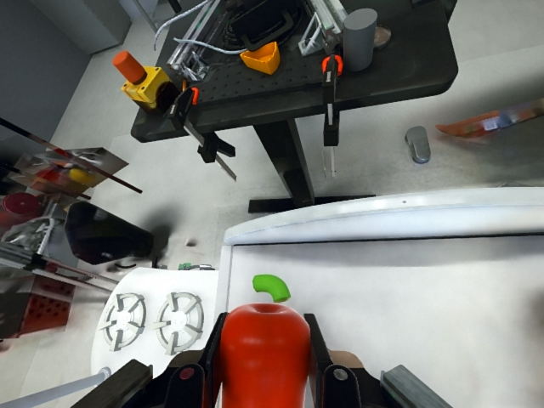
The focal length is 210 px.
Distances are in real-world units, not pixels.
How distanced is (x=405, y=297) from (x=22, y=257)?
1.205 meters

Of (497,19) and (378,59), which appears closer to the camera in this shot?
(378,59)

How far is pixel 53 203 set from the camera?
1.344 m

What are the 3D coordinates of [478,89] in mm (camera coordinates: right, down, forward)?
(985, -546, 1022)

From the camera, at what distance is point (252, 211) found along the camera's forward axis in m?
1.083

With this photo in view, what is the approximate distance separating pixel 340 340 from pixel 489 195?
0.108m

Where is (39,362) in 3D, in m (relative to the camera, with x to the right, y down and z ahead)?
(-1.236, 0.843, 1.136)

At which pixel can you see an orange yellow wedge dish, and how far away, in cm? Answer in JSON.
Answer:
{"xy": [267, 65], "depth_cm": 37.1}

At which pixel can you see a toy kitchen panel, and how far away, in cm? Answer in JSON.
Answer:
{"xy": [355, 222], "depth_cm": 11.5}

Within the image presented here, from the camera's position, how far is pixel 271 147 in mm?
596

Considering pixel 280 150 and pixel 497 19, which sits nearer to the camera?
pixel 280 150

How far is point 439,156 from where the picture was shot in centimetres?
95.7

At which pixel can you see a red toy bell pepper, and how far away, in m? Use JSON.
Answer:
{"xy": [273, 365], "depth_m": 0.089}

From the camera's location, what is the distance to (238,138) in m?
1.332

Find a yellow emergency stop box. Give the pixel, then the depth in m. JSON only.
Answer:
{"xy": [146, 81], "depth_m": 0.408}

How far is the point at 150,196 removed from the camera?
53.34 inches

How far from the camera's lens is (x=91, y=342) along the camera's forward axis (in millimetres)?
1096

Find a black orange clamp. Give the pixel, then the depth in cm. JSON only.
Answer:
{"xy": [330, 67], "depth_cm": 30.4}

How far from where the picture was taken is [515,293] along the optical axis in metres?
0.117

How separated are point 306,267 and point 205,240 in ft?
3.478

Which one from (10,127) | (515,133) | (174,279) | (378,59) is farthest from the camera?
(515,133)

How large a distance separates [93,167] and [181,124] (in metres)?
1.062

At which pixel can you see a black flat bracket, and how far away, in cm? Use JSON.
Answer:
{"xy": [272, 11], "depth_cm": 37.9}
